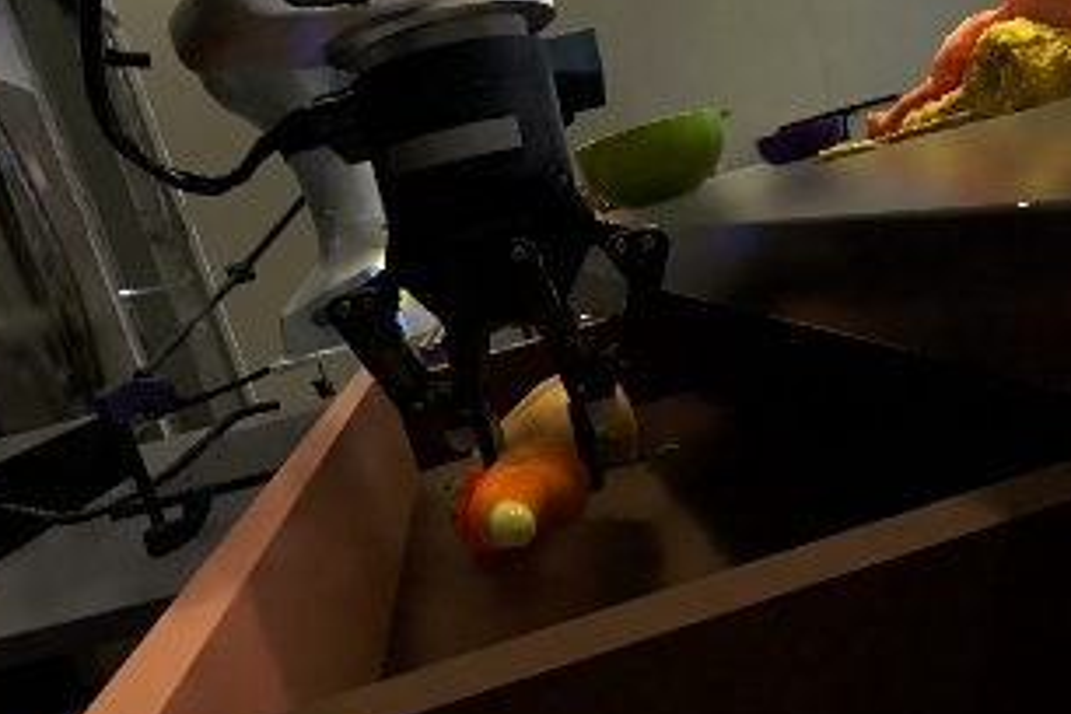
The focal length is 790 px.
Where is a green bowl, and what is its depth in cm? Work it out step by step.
Pixel: (631, 176)
Endpoints: (584, 185), (723, 142)
Apparent span = √((723 − 584)² + (185 − 142)²) = 145 px
Physical span ≈ 17.0 cm
Depth = focal length × physical span / apparent span = 790 × 17.0 / 145 = 92.6 cm
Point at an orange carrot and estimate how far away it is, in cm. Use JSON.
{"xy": [498, 516], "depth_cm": 20.8}
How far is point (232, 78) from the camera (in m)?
0.818
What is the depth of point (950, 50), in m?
0.743
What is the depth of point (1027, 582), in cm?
16.3
